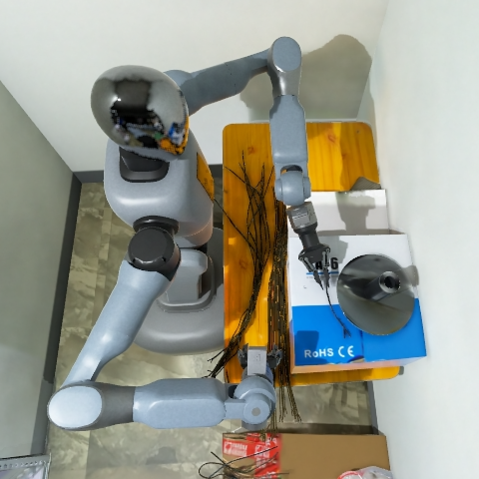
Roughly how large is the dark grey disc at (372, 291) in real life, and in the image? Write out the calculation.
True size: about 23.3 cm
Edge pixels: (346, 265), (405, 324)
Size in pixels = sqrt((405 - 346)^2 + (324 - 265)^2) = 83 px
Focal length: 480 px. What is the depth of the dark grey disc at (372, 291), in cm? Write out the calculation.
Depth = focal length * true size / size in pixels = 480 * 23.3 / 83 = 134.7 cm
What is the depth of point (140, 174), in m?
1.066
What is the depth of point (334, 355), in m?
1.330
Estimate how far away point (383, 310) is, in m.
1.360
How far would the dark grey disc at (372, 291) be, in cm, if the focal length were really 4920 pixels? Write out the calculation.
Depth = focal length * true size / size in pixels = 4920 * 23.3 / 83 = 1381.2 cm
